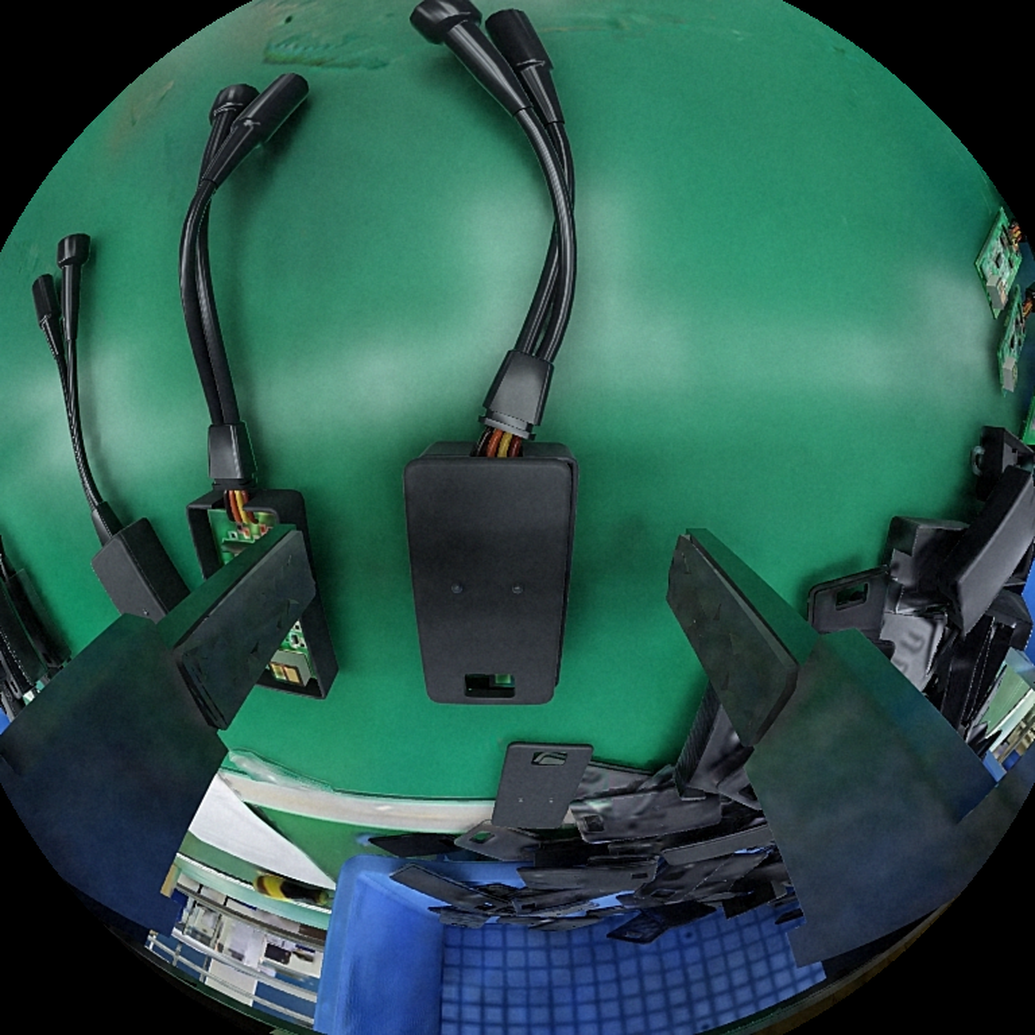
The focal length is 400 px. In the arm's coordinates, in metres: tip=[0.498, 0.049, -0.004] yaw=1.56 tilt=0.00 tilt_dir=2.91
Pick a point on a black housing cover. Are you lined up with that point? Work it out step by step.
Black housing cover: at (466, 506)
Where the gripper would land: (488, 540)
Offset right in the picture ≈ -0.004 m
Offset up in the picture ≈ 0.008 m
Picture right, in the arm's axes = (cos(yaw), sin(yaw)) = (cos(1.56), sin(1.56)) = (0.011, 1.000)
Picture up, in the arm's axes = (-sin(yaw), cos(yaw)) = (-1.000, 0.011)
Move = offset right * picture right + offset up * picture up = -0.004 * (0.011, 1.000) + 0.008 * (-1.000, 0.011) = (-0.008, -0.004) m
Target = tip + move = (0.498, 0.049) + (-0.008, -0.004) = (0.490, 0.045) m
Distance to move = sqrt((-0.008)^2 + (-0.004)^2) = 0.009 m
Lined up (within 0.02 m)? 0.009 < 0.02, so yes
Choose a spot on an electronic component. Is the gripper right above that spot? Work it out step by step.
Electronic component: at (235, 450)
Where the gripper would land: (488, 540)
Offset right in the picture ≈ -0.064 m
Offset up in the picture ≈ 0.020 m
Picture right, in the arm's axes = (cos(yaw), sin(yaw)) = (cos(1.56), sin(1.56)) = (0.011, 1.000)
Picture up, in the arm's axes = (-sin(yaw), cos(yaw)) = (-1.000, 0.011)
Move = offset right * picture right + offset up * picture up = -0.064 * (0.011, 1.000) + 0.020 * (-1.000, 0.011) = (-0.021, -0.064) m
Target = tip + move = (0.498, 0.049) + (-0.021, -0.064) = (0.477, -0.015) m
Distance to move = sqrt((-0.021)^2 + (-0.064)^2) = 0.067 m
Lined up (within 0.02 m)? 0.067 >= 0.02, so no
